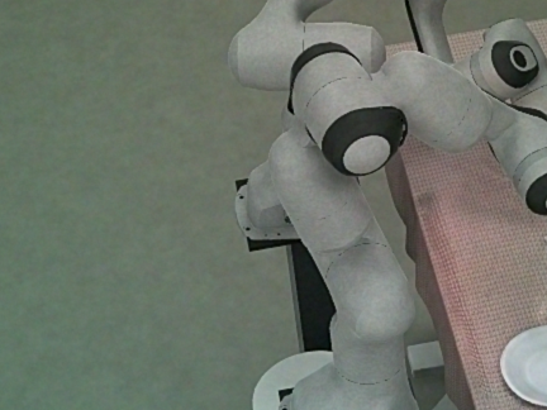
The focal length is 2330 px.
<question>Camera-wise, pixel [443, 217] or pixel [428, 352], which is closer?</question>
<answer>Pixel [443, 217]</answer>
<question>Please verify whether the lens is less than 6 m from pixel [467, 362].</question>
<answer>Yes</answer>
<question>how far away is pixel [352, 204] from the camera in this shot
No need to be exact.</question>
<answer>3.3 m</answer>
